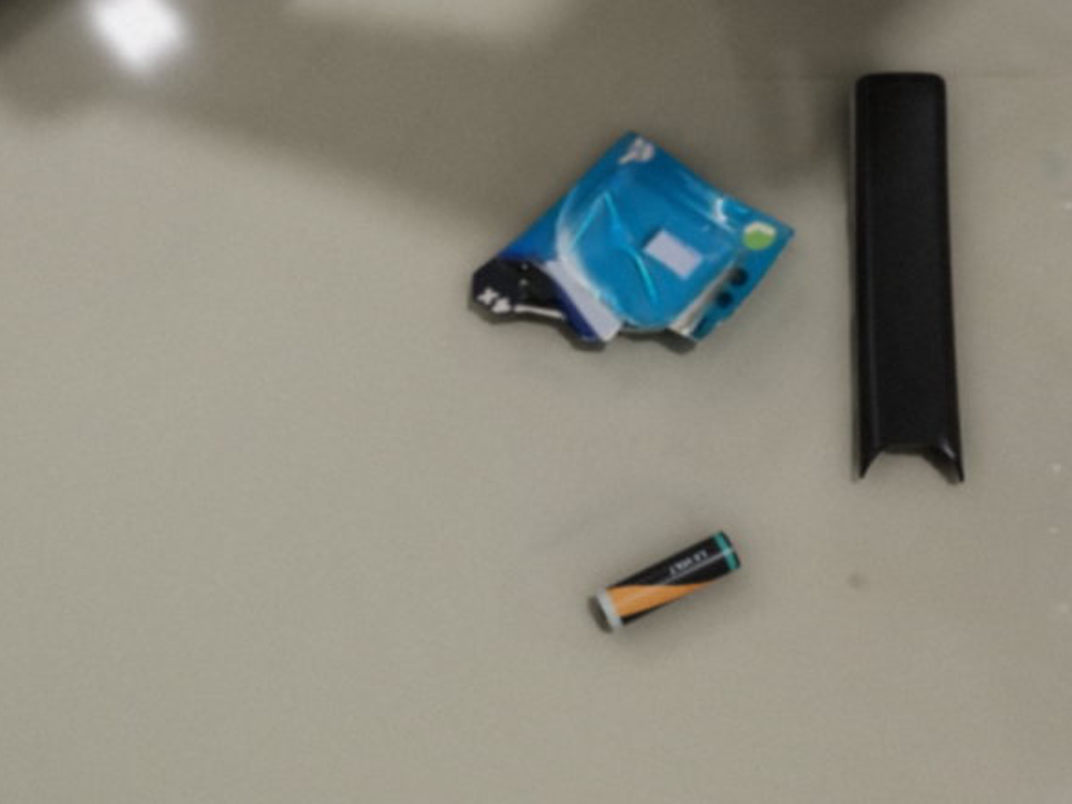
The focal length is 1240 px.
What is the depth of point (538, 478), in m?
0.451
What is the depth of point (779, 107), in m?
0.499
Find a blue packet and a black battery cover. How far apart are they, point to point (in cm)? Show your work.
Blue packet: at (648, 261), depth ~ 46.2 cm
Black battery cover: at (904, 160), depth ~ 46.6 cm
Gap in the image plane ~ 10.3 cm
Depth gap = 46.6 - 46.2 = 0.4 cm
Straight-line distance = sqrt(gap in the image plane**2 + depth gap**2) = sqrt(10.3**2 + 0.4**2) = 10.3 cm
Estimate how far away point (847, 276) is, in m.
0.467
